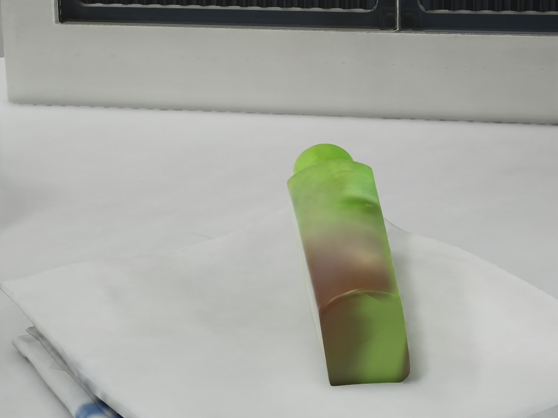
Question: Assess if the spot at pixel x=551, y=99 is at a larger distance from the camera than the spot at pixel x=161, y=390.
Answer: yes

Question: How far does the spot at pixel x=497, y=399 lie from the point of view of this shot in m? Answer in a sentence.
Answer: Measured from the camera, the spot at pixel x=497, y=399 is 0.427 m away.

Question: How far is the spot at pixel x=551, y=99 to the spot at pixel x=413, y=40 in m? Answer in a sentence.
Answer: In the real scene, the spot at pixel x=551, y=99 and the spot at pixel x=413, y=40 are separated by 0.078 m, point to point.

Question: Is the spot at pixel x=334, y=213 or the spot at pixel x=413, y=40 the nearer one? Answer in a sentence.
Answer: In this photo, of the spot at pixel x=334, y=213 and the spot at pixel x=413, y=40, the one closer to the camera is the spot at pixel x=334, y=213.

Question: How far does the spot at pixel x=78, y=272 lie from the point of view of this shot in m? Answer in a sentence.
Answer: The camera sees the spot at pixel x=78, y=272 at a depth of 0.522 m.

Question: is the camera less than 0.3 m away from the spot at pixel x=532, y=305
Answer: no

